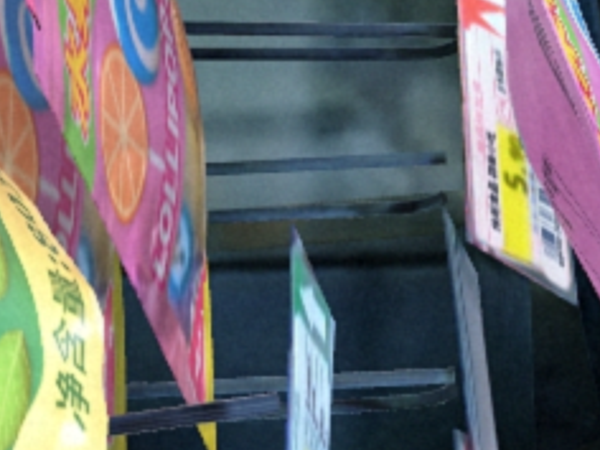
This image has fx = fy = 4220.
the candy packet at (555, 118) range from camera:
115.4 centimetres.
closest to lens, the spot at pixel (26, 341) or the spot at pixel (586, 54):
The spot at pixel (26, 341).
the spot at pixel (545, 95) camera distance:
115.6 centimetres.
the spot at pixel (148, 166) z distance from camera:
114.0 centimetres.
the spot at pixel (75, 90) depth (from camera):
106.9 centimetres.
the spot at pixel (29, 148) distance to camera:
114.5 centimetres.
